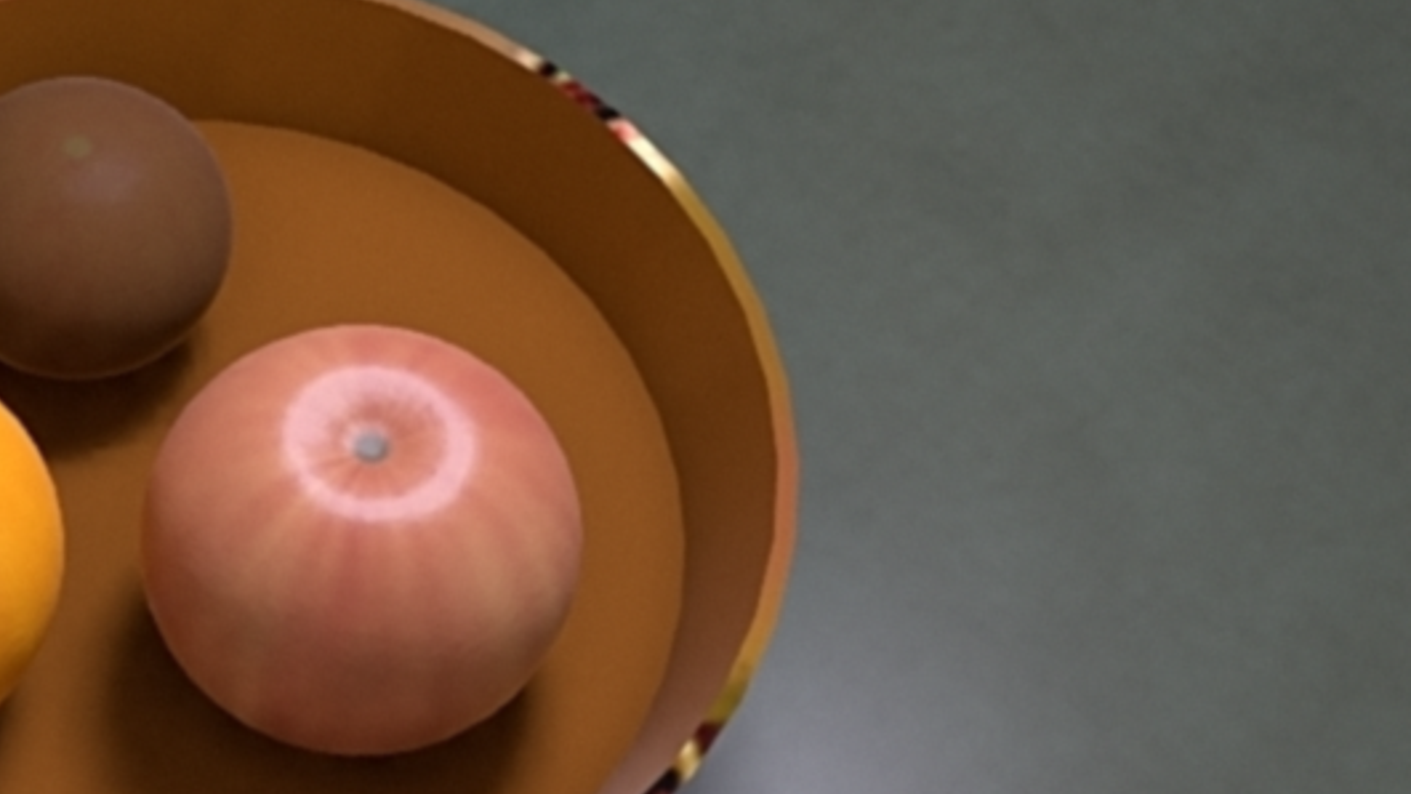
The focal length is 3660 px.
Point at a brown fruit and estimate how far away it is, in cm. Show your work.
Pixel: (41, 273)
Opposite edges: (77, 77), (77, 377)
Span in the image = 377 − 77 = 300 px
True span ≈ 6.1 cm
Distance from the camera = focal length × true span / span in the image = 3660 × 6.1 / 300 = 74.4 cm
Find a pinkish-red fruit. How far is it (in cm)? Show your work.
Pixel: (368, 576)
Opposite edges: (138, 539), (583, 539)
Span in the image = 583 − 138 = 445 px
True span ≈ 8.3 cm
Distance from the camera = focal length × true span / span in the image = 3660 × 8.3 / 445 = 68.3 cm
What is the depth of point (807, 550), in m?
0.82
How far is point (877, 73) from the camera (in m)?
0.91
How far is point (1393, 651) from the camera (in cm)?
81.7
